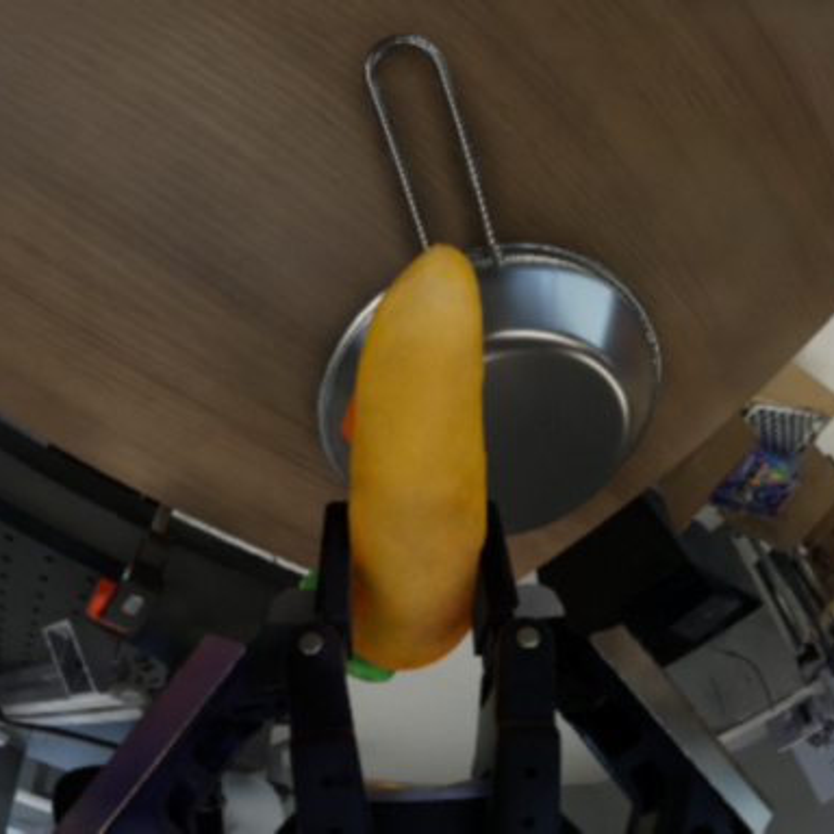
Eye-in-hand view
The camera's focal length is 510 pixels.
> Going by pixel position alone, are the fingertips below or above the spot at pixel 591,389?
below
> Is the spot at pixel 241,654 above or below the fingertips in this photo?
below
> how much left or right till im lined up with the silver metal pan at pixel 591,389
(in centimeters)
6.1 to the right
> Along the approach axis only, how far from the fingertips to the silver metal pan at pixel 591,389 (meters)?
0.037
